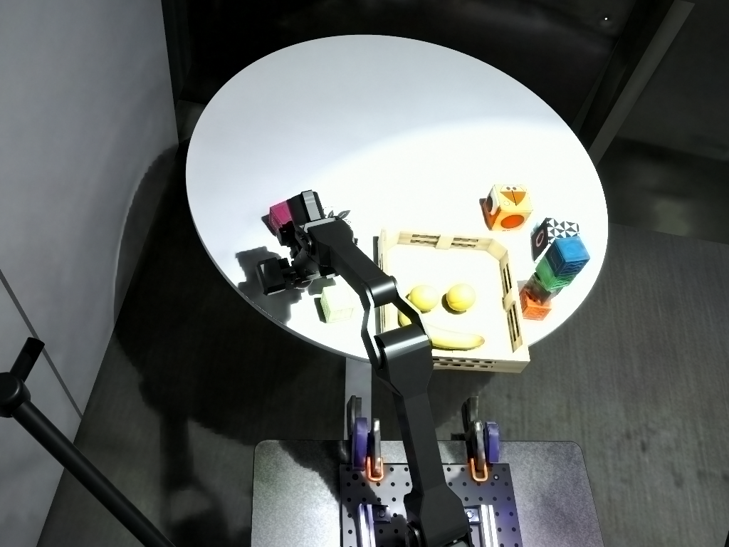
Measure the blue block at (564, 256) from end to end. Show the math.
Physical span: about 7.2 cm
Opposite edges: (548, 264), (585, 247)
Span in pixels = sqrt((585 - 548)^2 + (264 - 247)^2) = 41 px
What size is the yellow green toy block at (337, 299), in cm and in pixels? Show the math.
Physical span: about 7.2 cm
Opposite edges: (335, 285), (341, 321)
Span in pixels = sqrt((341 - 335)^2 + (321 - 285)^2) = 36 px
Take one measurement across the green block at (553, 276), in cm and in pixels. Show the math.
Physical span: about 7.2 cm
Opposite edges: (536, 266), (567, 285)
Span in pixels = sqrt((567 - 536)^2 + (285 - 266)^2) = 36 px
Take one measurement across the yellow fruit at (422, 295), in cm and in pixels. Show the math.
Physical span: about 5.6 cm
Opposite edges: (414, 287), (434, 307)
Span in pixels = sqrt((434 - 414)^2 + (307 - 287)^2) = 28 px
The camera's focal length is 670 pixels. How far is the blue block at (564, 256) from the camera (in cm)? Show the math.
Distance = focal length * physical span / span in pixels = 670 * 7.2 / 41 = 117.7 cm
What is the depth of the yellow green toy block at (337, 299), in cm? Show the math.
Distance = focal length * physical span / span in pixels = 670 * 7.2 / 36 = 134.0 cm
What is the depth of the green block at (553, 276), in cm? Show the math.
Distance = focal length * physical span / span in pixels = 670 * 7.2 / 36 = 134.0 cm
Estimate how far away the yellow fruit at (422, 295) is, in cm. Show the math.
Distance = focal length * physical span / span in pixels = 670 * 5.6 / 28 = 134.0 cm
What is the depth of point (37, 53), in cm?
123.4
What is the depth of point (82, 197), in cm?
157.5
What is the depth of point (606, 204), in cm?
247.0
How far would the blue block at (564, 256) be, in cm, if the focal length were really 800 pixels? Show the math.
Distance = focal length * physical span / span in pixels = 800 * 7.2 / 41 = 140.5 cm
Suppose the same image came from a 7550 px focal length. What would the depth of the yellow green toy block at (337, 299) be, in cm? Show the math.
Distance = focal length * physical span / span in pixels = 7550 * 7.2 / 36 = 1510.0 cm
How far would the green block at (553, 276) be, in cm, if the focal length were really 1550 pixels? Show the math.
Distance = focal length * physical span / span in pixels = 1550 * 7.2 / 36 = 310.0 cm
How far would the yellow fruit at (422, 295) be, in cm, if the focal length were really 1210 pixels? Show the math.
Distance = focal length * physical span / span in pixels = 1210 * 5.6 / 28 = 242.0 cm
